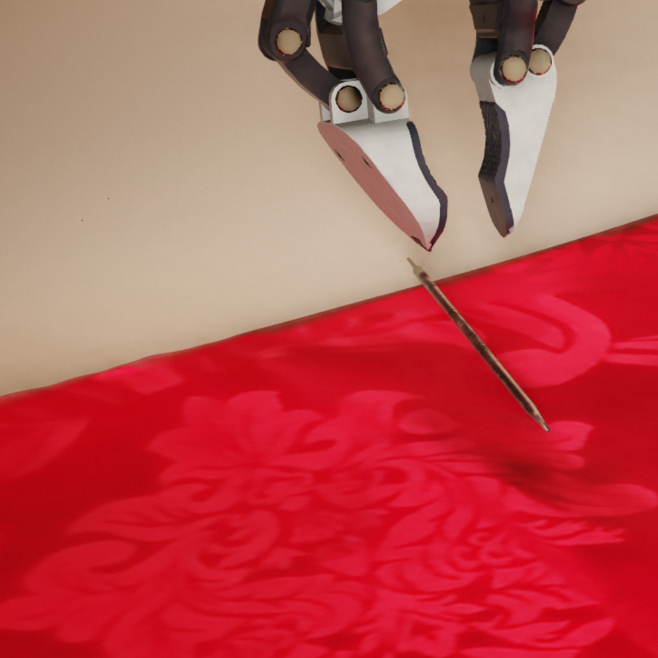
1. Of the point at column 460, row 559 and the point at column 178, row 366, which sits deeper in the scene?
The point at column 178, row 366.
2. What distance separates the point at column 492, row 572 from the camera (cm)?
61.4 cm.
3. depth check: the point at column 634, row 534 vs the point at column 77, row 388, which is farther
The point at column 77, row 388.
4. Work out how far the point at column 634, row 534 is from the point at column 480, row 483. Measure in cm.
5.1 cm.
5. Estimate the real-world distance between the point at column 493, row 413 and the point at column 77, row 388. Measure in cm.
13.3 cm.
